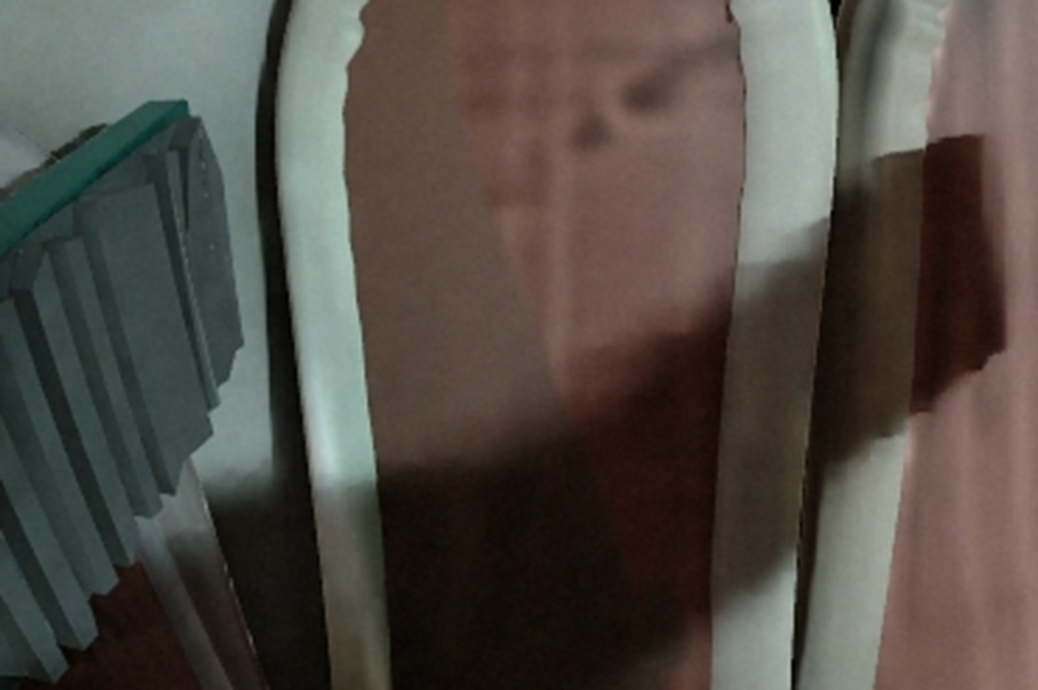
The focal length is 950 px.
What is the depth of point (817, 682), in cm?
10.4
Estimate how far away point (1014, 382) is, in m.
0.099
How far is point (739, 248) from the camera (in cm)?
9.1
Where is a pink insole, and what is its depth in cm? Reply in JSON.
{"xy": [568, 164], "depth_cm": 9.0}
